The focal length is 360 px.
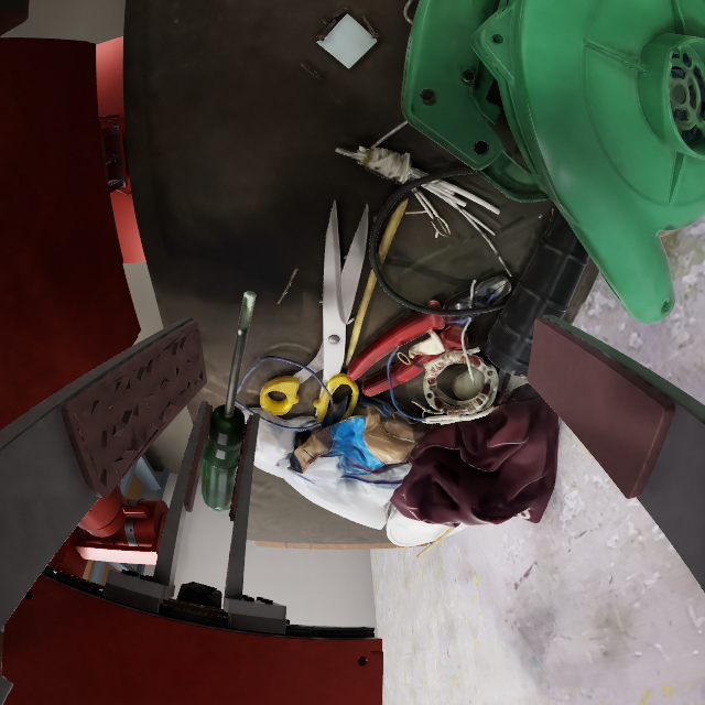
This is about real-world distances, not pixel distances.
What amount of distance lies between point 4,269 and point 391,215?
30.1 cm

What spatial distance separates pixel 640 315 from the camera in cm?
18.2

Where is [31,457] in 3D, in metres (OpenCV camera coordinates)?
(-0.049, 0.016, 0.037)

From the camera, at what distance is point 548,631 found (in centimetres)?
30.1

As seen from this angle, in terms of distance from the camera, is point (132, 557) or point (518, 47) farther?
point (132, 557)

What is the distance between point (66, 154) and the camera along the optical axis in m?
0.182

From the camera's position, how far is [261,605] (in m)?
0.118

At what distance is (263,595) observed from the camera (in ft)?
4.606

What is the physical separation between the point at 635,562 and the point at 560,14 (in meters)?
0.390

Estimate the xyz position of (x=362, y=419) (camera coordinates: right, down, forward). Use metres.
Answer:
(0.012, 0.075, 0.400)

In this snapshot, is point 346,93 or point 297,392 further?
point 297,392

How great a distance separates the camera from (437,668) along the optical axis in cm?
59.8

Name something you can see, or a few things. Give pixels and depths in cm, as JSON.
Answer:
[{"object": "silver scissors", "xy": [343, 296], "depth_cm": 33.9}, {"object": "stator", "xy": [480, 386], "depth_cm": 37.5}, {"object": "green fan base housing", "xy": [453, 69], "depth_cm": 15.5}, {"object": "black power cord", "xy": [458, 170], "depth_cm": 26.1}]

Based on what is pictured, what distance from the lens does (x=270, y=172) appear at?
265mm

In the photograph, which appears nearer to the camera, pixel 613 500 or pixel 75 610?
pixel 75 610

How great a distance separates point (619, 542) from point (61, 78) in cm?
60.9

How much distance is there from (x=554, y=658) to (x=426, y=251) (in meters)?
0.497

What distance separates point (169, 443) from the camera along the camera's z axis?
1.676 metres
